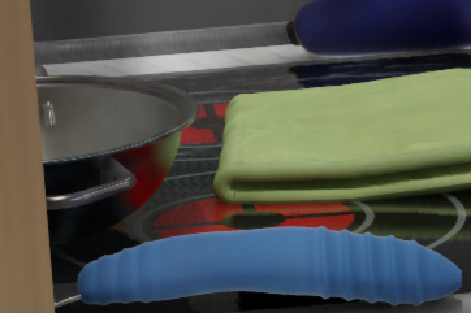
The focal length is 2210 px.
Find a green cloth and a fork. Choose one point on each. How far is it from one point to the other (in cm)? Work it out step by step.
Green cloth: pixel (336, 144), depth ≈ 59.8 cm
Fork: pixel (198, 270), depth ≈ 48.6 cm
Offset in the image plane ≈ 5.7 cm
Depth offset = 59.8 - 48.6 = 11.2 cm
Straight-line distance = √(offset in the image plane² + depth offset²) = √(5.7² + 11.2²) = 12.6 cm
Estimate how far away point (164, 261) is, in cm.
48.8
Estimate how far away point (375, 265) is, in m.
0.48
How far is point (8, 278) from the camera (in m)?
0.47
